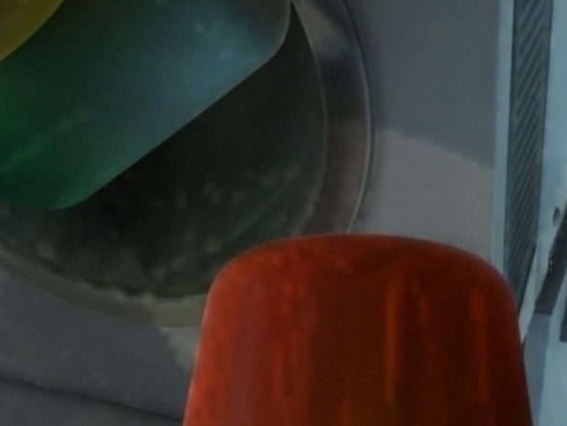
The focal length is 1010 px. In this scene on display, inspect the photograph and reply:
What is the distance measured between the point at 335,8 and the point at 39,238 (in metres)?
0.141

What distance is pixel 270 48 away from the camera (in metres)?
0.260

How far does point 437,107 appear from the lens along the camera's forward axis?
227 mm

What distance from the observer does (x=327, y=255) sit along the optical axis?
0.169 meters

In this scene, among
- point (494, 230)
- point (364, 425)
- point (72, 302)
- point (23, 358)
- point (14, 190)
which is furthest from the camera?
point (23, 358)

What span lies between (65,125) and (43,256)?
68 millimetres

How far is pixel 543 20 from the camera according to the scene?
27.5cm

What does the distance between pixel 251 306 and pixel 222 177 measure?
0.152 meters

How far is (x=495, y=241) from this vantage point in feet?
0.800

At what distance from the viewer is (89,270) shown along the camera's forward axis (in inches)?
12.35

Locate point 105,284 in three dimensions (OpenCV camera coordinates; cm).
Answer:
(-5.4, 2.1, 30.9)

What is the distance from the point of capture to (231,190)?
0.317 m

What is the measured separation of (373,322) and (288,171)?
0.141m

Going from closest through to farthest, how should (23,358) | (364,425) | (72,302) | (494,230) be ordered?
(364,425), (494,230), (72,302), (23,358)

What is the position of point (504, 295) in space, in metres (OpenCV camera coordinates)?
(0.039, 0.015, 0.178)

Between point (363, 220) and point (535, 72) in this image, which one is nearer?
point (363, 220)

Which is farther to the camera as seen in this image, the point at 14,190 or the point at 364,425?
the point at 14,190

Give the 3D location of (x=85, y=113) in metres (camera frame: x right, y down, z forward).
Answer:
(-0.049, -0.025, 0.258)

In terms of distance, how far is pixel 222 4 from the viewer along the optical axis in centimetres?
24.2

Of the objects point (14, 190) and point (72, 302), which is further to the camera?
point (72, 302)

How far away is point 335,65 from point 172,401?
14.6 cm

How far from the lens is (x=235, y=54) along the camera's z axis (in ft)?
0.821
